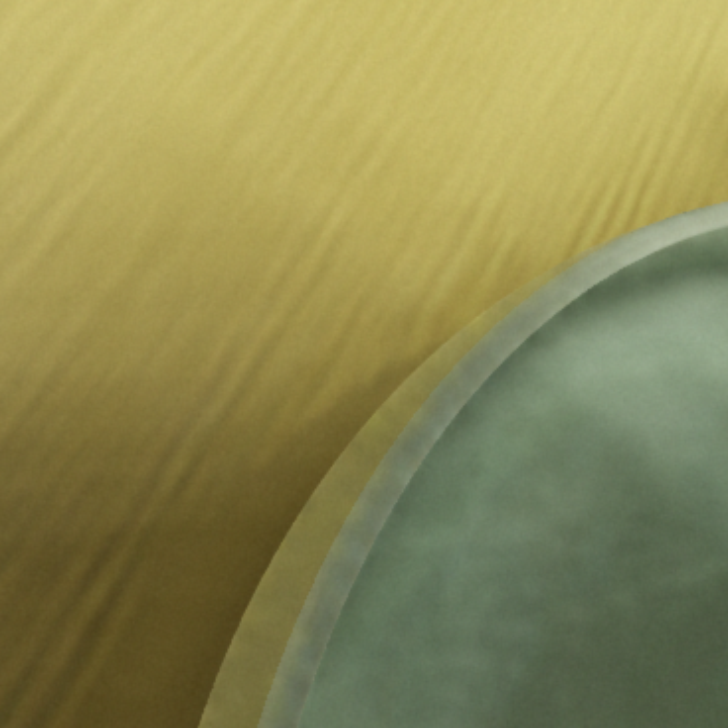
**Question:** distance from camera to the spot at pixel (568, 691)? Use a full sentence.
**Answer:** The distance from the camera to the spot at pixel (568, 691) is 16.9cm.

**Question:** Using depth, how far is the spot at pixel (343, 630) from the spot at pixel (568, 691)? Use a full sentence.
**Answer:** The straight-line distance between the spot at pixel (343, 630) and the spot at pixel (568, 691) is 3.6cm.

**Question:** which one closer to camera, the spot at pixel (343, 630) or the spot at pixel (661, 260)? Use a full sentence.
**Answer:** Between the spot at pixel (661, 260) and the spot at pixel (343, 630), the nearer to the camera turns out to be the spot at pixel (343, 630).

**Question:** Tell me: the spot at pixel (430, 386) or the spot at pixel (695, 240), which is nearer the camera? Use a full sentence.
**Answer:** Comparing the spot at pixel (430, 386) and the spot at pixel (695, 240), the smaller distance from the camera belongs to the spot at pixel (430, 386).

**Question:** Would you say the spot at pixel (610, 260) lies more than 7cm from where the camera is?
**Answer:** Yes.

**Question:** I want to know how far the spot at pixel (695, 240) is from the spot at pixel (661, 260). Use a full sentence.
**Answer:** The straight-line distance between the spot at pixel (695, 240) and the spot at pixel (661, 260) is 0.8cm.

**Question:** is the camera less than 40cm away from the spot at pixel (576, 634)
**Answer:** Yes.

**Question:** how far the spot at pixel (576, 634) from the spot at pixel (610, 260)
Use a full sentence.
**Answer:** The vector from the spot at pixel (576, 634) to the spot at pixel (610, 260) has a length of 5.5cm.

